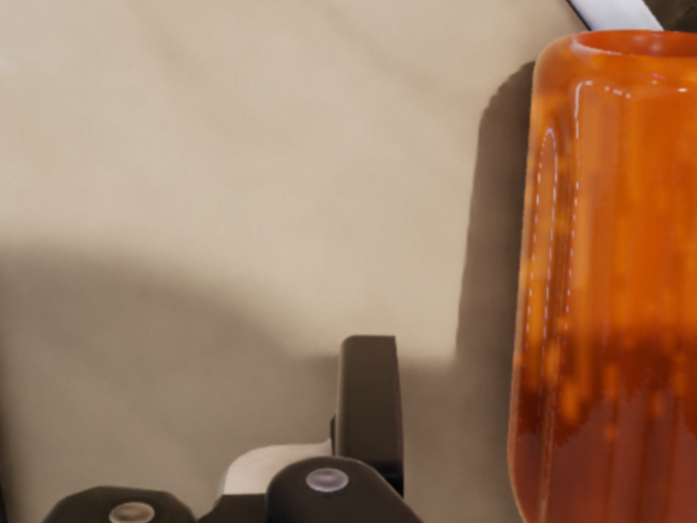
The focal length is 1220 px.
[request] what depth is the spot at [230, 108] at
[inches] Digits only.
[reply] 6.6
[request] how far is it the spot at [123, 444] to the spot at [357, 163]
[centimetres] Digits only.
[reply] 6.1
